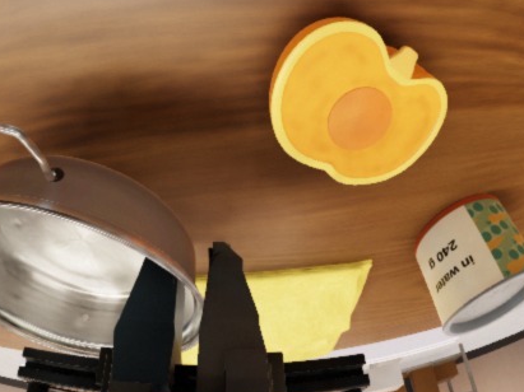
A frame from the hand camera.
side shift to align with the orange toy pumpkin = Right by 1.8 inches
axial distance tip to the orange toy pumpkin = 0.6 inches
